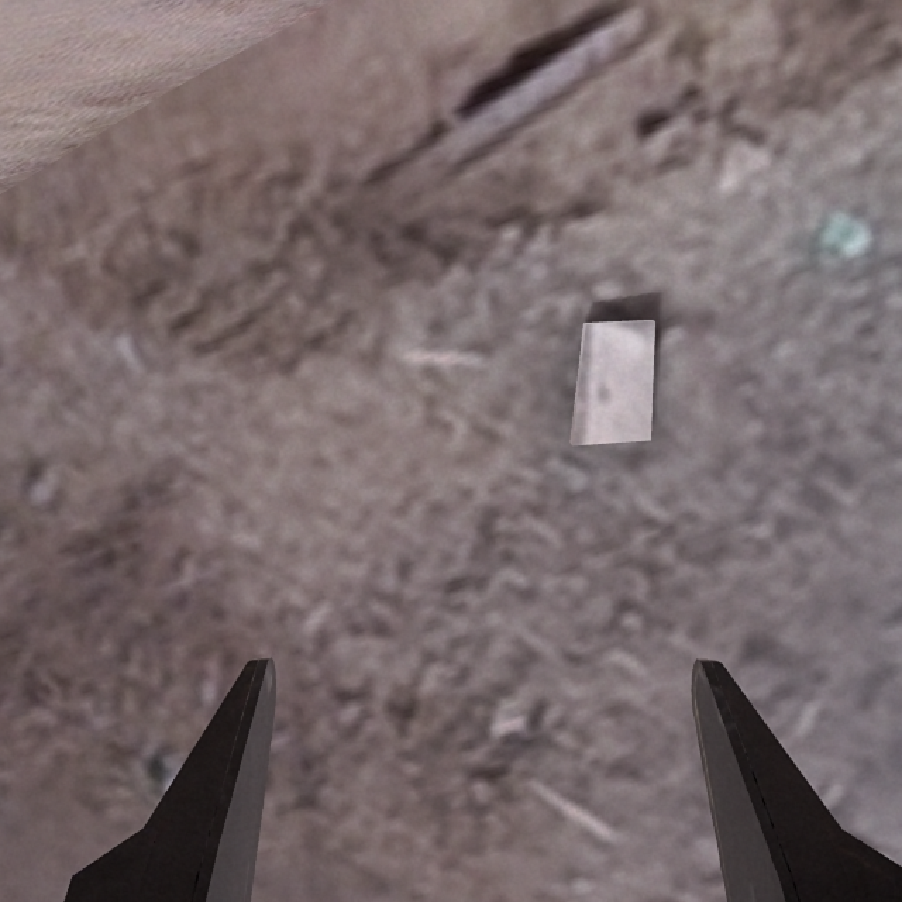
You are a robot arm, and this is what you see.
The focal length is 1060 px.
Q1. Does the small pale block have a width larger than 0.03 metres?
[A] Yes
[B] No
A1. B

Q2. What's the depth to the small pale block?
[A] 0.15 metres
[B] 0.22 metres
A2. B

